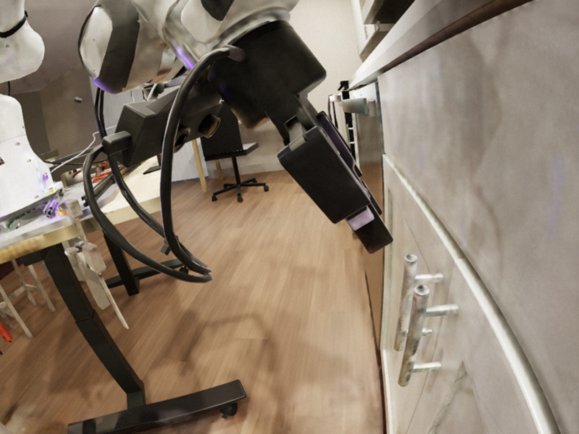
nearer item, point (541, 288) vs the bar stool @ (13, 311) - Point (541, 288)
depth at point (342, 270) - 1.443 m
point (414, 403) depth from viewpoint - 0.311 m
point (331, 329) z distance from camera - 1.071 m
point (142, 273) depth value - 1.484 m
